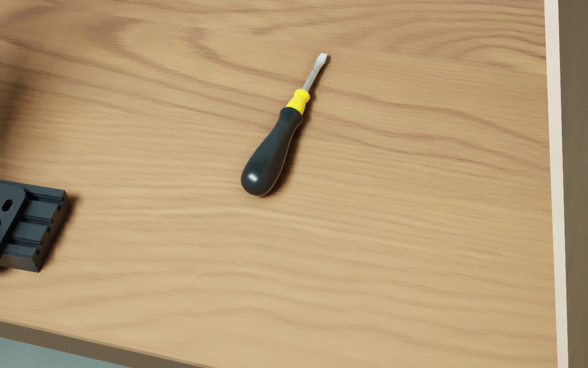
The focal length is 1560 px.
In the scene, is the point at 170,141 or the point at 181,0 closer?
the point at 170,141

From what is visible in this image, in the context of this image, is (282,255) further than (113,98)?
No

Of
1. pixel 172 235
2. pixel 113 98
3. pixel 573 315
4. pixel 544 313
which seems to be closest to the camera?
pixel 573 315

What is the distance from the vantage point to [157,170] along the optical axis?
1.16 meters

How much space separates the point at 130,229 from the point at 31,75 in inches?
7.49

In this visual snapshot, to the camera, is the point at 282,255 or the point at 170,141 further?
the point at 170,141

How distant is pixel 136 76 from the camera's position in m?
1.22

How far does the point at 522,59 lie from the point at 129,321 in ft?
1.17

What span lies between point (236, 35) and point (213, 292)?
24.9 cm

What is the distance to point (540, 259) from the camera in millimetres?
1056

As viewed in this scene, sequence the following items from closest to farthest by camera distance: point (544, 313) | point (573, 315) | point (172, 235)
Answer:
point (573, 315) < point (544, 313) < point (172, 235)

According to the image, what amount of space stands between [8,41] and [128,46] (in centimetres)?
10.4

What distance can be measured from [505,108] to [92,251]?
1.046 feet

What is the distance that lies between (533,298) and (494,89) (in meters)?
0.19

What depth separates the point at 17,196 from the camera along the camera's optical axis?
1.12 metres

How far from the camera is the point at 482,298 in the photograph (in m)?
1.04

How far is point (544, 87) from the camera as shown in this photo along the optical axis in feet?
3.78

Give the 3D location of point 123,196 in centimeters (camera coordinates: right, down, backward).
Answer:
(-12.5, 0.9, -114.8)

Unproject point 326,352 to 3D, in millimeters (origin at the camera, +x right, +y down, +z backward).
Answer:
(22, 111, -1035)

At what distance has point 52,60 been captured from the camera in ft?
4.10

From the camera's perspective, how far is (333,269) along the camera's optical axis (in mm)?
1077

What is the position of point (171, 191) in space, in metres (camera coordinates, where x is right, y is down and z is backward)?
(-0.090, 0.006, -1.144)

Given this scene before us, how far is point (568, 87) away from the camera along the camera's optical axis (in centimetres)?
71.8
